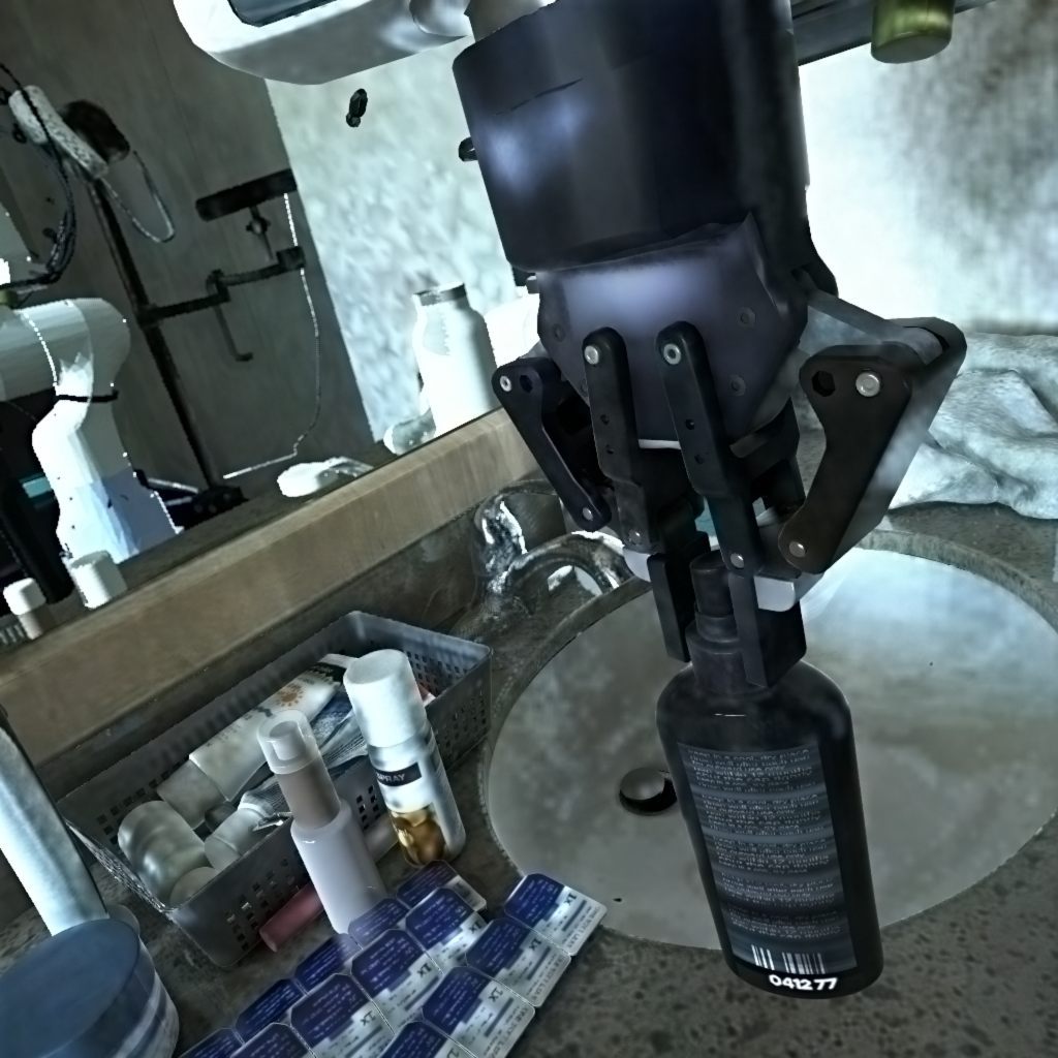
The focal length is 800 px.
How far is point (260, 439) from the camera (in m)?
0.561
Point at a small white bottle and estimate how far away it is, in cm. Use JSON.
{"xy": [318, 832], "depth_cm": 37.9}
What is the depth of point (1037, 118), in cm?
67.4
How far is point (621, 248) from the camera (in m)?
0.168
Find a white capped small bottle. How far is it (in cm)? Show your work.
Location: (408, 806)
Endpoints: (386, 807), (450, 786)
Size in pixels = sqrt((450 - 386)^2 + (807 - 786)^2) = 67 px
True size: about 3.5 cm
Depth = focal length * true size / size in pixels = 800 * 3.5 / 67 = 41.8 cm
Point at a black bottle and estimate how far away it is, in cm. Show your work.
Location: (778, 786)
Endpoints: (678, 802), (855, 751)
Size in pixels = sqrt((855 - 678)^2 + (802 - 751)^2) = 184 px
True size: about 5.9 cm
Depth = focal length * true size / size in pixels = 800 * 5.9 / 184 = 25.7 cm
